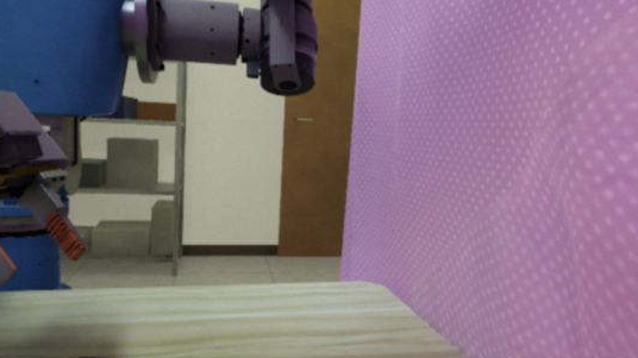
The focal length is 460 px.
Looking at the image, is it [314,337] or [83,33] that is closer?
[314,337]

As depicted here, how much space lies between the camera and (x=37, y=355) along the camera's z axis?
40.6 centimetres

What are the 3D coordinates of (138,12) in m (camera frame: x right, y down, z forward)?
(-0.237, -0.219, 0.593)

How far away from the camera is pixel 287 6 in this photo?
66.5cm

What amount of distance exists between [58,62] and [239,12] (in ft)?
0.848

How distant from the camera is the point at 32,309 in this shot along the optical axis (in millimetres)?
499

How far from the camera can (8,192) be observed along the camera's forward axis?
35.8cm

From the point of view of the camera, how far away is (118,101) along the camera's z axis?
69.0 cm

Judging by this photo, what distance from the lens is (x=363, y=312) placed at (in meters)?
0.548

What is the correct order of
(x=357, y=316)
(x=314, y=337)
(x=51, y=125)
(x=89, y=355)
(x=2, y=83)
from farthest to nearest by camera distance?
(x=51, y=125), (x=2, y=83), (x=357, y=316), (x=314, y=337), (x=89, y=355)

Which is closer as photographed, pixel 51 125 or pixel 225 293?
pixel 225 293

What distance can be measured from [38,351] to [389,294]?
40.0 cm

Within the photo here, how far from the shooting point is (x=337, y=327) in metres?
0.501

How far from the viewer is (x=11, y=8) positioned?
0.556m

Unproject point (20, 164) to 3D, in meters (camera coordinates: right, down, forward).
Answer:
(-0.212, -0.010, 0.322)

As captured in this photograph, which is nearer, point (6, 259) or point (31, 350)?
point (6, 259)

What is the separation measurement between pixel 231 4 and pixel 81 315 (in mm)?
462

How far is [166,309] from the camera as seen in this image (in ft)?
1.707

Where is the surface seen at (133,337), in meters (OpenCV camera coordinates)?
(-0.182, 0.155, 0.451)

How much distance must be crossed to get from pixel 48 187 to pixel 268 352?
243 mm

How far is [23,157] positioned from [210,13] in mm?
402

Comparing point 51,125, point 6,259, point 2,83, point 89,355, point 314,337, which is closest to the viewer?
point 6,259

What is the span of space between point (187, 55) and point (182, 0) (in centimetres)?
7.7
